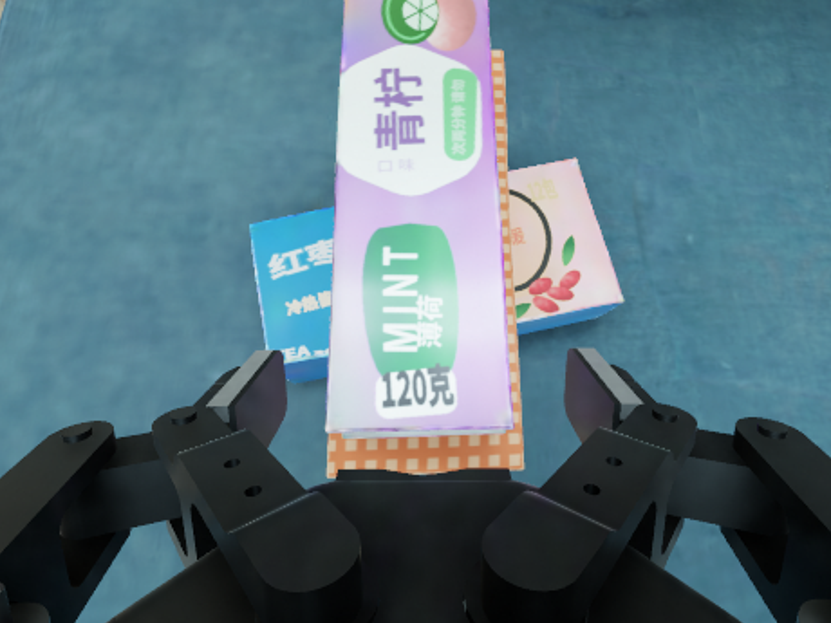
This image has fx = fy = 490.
Relative to the jaws, the side-to-side position of the point at (589, 255) is four inches to the right.
The purple toothpaste box at (434, 38) lies roughly five inches from the fingertips.
Centering the claw on the point at (403, 147) means moving it zero inches to the left and three inches up.
Seen from the camera, the point at (403, 147) lies at a depth of seven inches.
